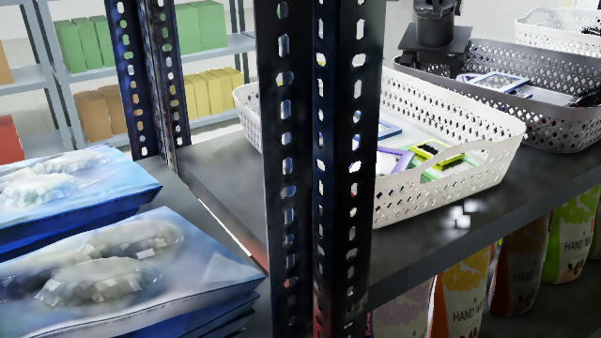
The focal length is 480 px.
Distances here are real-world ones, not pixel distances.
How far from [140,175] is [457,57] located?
20.19 inches

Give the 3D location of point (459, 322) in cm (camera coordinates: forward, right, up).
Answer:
(77.6, 25.9, -25.0)

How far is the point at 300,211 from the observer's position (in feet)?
1.065

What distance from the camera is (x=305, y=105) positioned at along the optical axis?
292 millimetres

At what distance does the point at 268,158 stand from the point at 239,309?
123 mm

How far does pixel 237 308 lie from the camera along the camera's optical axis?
0.340 m

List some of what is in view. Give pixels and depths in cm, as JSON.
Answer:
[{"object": "blue pack", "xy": [132, 261], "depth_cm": 32.1}]

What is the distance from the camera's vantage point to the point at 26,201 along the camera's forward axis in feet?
1.352

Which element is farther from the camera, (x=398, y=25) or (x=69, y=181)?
(x=398, y=25)

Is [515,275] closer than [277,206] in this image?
No

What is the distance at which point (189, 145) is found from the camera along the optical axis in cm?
69.1

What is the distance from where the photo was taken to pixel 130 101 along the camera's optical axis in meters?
0.620

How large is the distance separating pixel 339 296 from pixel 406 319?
0.361 metres

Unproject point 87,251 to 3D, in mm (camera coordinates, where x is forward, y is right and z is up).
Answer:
(339, -151, -58)

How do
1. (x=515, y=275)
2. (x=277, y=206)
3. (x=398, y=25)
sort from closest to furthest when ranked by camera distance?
(x=277, y=206)
(x=515, y=275)
(x=398, y=25)

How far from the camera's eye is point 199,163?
63.6cm

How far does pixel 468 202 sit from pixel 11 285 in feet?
1.444

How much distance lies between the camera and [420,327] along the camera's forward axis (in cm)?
72.4
